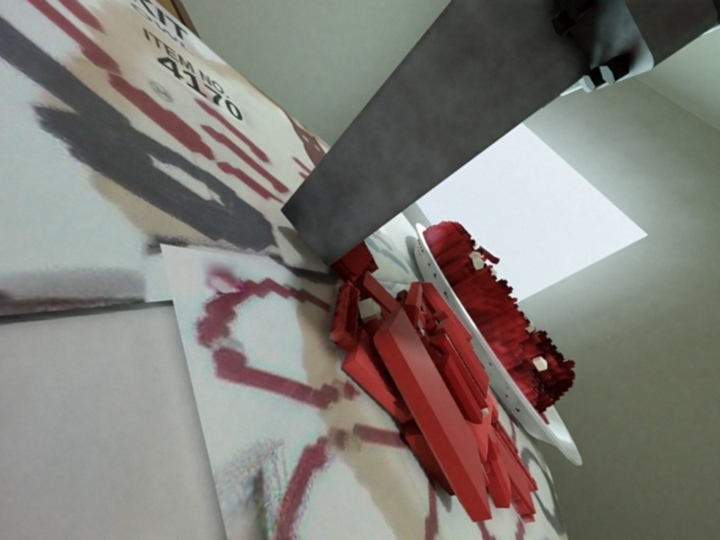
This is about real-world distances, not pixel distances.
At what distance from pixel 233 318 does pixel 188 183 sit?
4.9cm

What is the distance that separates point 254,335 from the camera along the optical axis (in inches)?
2.66

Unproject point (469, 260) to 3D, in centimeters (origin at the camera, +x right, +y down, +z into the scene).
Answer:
(11.5, -1.0, 26.1)

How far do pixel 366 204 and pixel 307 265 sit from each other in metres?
0.042

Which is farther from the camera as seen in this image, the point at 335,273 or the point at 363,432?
the point at 335,273

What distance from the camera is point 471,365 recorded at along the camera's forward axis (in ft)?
0.425

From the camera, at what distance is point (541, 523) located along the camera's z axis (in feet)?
0.477

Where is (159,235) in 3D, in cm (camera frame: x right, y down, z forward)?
(-5.1, -0.9, 6.3)

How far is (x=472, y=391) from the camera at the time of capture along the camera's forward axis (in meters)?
0.124

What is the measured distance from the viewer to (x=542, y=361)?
20.9 cm

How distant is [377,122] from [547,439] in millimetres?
329

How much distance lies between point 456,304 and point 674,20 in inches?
8.67

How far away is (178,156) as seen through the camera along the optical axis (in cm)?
8.5

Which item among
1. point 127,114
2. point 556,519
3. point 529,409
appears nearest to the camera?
point 127,114

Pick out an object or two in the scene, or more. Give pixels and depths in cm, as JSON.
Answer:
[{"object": "thin red brick", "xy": [344, 316], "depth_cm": 9.4}]

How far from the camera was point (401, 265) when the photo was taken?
0.246 meters

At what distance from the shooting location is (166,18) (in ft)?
0.476

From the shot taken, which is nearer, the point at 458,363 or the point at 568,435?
the point at 458,363
